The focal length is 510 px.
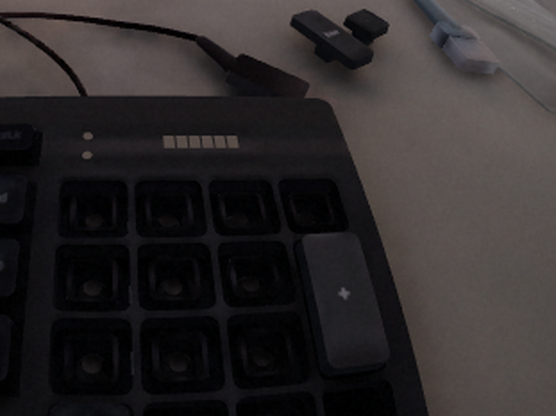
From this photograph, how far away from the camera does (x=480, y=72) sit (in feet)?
0.793

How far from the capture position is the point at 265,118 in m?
0.153

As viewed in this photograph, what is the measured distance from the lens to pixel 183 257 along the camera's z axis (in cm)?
12.0

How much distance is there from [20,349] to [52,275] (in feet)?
0.062

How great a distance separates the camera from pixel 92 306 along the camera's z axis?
0.109 meters

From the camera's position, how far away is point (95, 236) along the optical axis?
120 mm

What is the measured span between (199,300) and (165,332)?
0.046 feet

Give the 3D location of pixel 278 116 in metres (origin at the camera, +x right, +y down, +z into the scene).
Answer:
(0.000, -0.027, 0.154)

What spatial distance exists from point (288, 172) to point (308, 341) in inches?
1.92

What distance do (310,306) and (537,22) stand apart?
0.270 m

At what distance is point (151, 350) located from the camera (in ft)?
0.359

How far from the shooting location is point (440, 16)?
0.258m

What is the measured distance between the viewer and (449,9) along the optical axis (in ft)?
0.915

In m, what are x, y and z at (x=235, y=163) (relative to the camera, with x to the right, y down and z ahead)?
(-0.012, -0.012, 0.139)

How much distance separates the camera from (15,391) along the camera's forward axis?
3.51 inches

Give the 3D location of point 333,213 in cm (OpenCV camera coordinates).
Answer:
(1.6, 0.2, 14.6)
